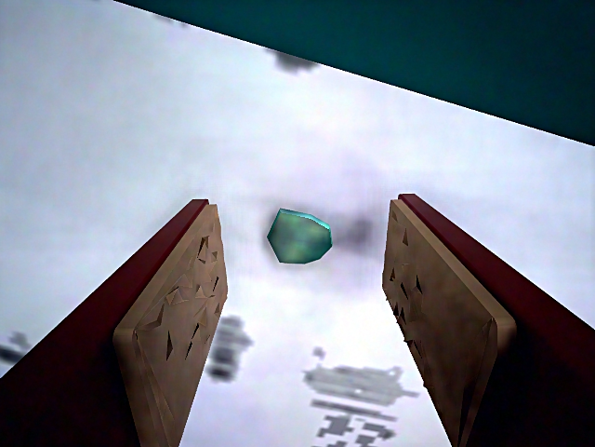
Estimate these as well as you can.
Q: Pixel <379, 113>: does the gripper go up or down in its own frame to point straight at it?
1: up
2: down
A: 1: up
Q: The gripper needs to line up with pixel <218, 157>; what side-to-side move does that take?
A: left by 2.0 cm
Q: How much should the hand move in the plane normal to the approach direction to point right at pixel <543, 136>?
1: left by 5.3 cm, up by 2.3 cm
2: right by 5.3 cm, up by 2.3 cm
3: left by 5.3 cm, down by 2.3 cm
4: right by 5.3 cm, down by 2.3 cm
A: 2: right by 5.3 cm, up by 2.3 cm
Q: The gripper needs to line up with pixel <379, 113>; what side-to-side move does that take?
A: right by 1.6 cm
